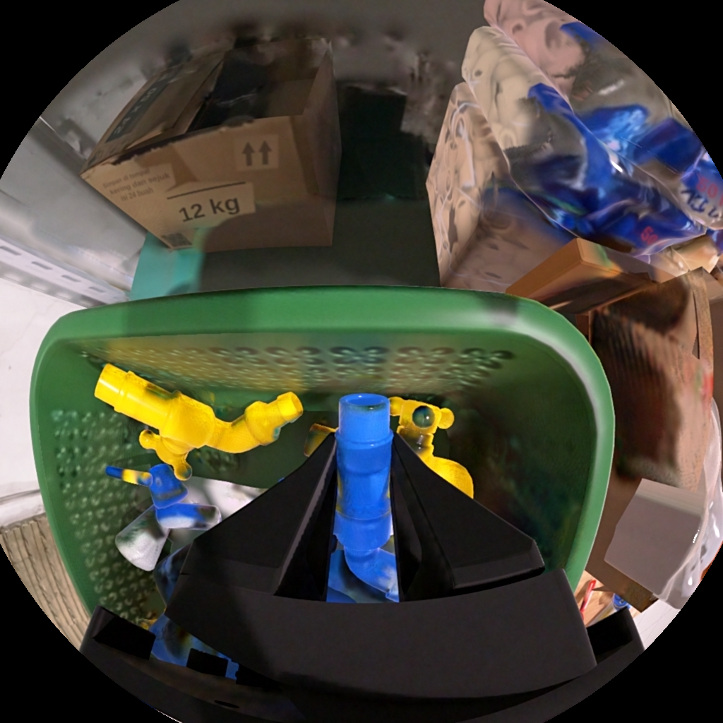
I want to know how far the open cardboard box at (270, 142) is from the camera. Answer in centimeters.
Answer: It's 16.4 centimeters away.
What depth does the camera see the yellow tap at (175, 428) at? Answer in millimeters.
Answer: The depth is 117 millimeters.
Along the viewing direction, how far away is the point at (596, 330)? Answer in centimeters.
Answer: I'd estimate 16.1 centimeters.
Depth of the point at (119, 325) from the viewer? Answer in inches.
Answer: Maybe 2.9 inches.
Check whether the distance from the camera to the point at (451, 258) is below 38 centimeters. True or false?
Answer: True
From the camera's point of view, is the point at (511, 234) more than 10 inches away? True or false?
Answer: False
